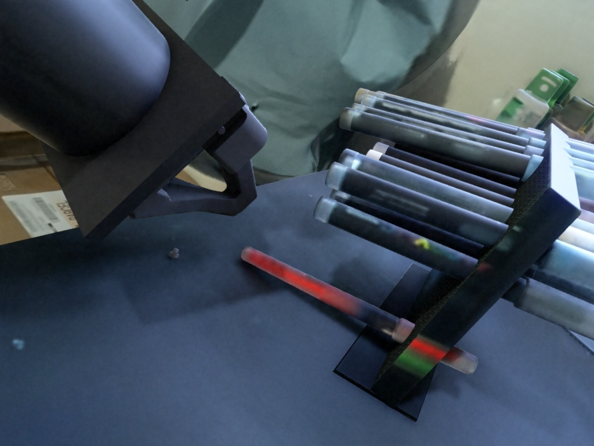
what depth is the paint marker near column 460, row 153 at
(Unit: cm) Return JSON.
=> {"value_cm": 22.6}
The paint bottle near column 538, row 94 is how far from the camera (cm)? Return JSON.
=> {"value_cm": 45.6}
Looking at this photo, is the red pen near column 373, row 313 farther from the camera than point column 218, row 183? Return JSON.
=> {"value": false}
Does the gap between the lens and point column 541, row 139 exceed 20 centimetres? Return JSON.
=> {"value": true}
